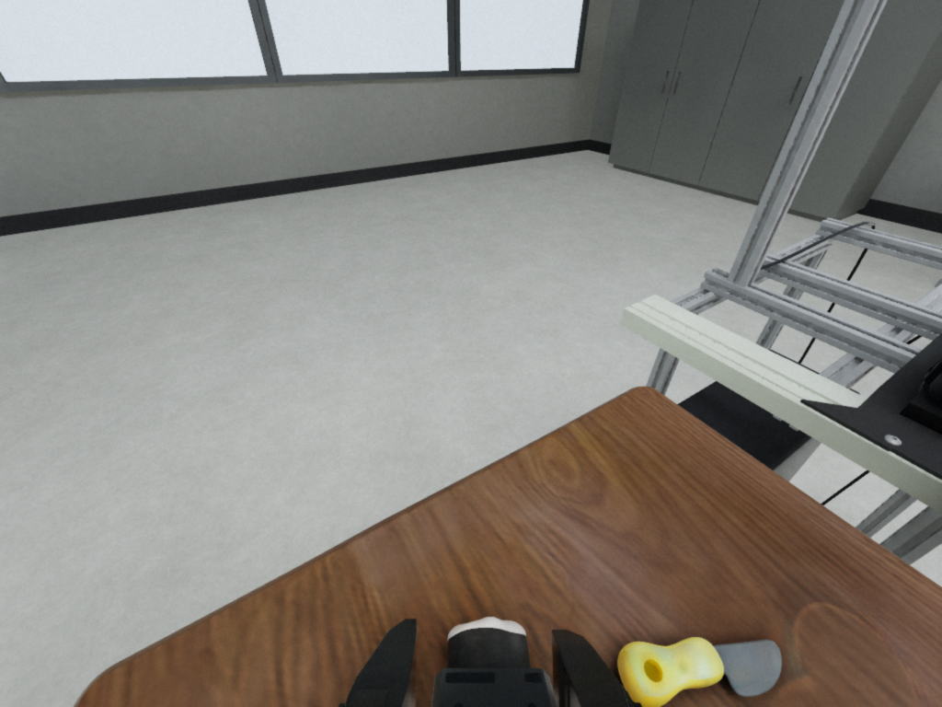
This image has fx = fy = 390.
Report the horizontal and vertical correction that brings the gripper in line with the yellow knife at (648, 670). 0.076 m to the right and 0.025 m down.
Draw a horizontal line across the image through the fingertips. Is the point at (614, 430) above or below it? In the image, the point at (614, 430) is above the fingertips.
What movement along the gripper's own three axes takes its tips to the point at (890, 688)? Move 0.189 m to the right, 0.034 m down and 0.028 m forward.
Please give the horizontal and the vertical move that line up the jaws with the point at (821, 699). Translate 0.155 m to the right and 0.037 m down.
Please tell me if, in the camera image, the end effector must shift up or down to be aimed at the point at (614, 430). Up, in the image.
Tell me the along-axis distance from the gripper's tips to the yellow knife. Roughly 0.026 m.
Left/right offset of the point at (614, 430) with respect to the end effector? 0.106 m to the right.
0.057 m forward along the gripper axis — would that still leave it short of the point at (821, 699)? no
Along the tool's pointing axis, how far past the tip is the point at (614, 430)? 0.145 m ahead.
